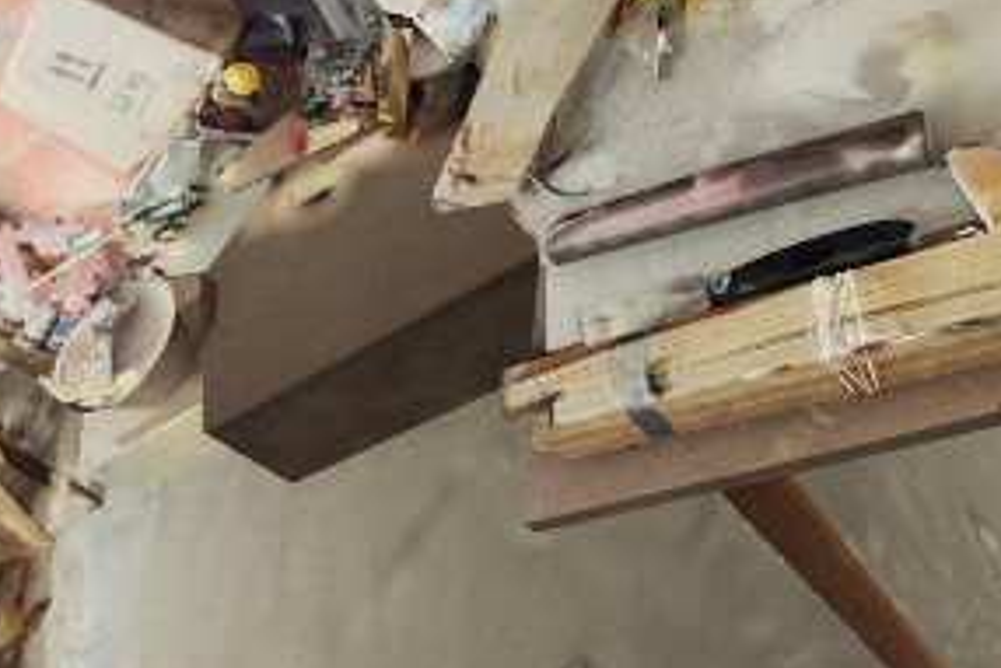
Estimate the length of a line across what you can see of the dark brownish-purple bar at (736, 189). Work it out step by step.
Physical span ≈ 23.6 cm
Edge pixels: (543, 242), (930, 137)
Span in pixels = √((930 - 543)² + (242 - 137)²) = 401 px
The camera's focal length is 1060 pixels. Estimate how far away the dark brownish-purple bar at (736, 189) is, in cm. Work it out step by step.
Distance = focal length · physical span / span in pixels = 1060 · 23.6 / 401 = 62.4 cm
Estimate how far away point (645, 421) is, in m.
0.59
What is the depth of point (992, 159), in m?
0.56
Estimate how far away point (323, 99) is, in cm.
178.3
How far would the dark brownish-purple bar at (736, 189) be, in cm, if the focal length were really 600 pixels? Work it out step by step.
Distance = focal length · physical span / span in pixels = 600 · 23.6 / 401 = 35.3 cm
